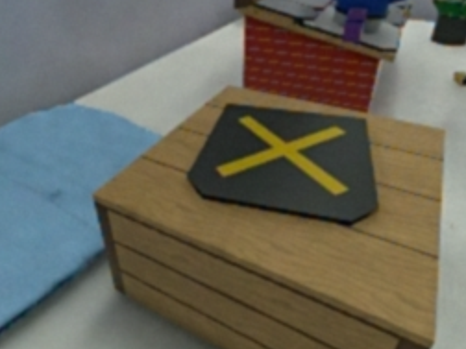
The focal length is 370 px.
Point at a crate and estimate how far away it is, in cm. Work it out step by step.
Pixel: (220, 281)
Edge pixels: (159, 141), (436, 298)
Size in the image = √((436 − 159)² + (298 − 141)²) = 318 px
Physical size ≈ 20.0 cm
Distance from the camera = focal length × physical size / size in the image = 370 × 20.0 / 318 = 23.3 cm
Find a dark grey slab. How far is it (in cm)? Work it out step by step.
Pixel: (265, 156)
Edge pixels: (203, 146), (374, 175)
Size in the image = √((374 − 203)² + (175 − 146)²) = 173 px
Physical size ≈ 12.1 cm
Distance from the camera = focal length × physical size / size in the image = 370 × 12.1 / 173 = 25.9 cm
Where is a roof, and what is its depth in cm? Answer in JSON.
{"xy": [294, 13], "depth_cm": 47.4}
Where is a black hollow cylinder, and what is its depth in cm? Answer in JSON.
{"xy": [441, 30], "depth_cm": 78.0}
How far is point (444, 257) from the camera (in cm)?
31.4
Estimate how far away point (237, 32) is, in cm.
91.1
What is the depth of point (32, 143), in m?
0.44
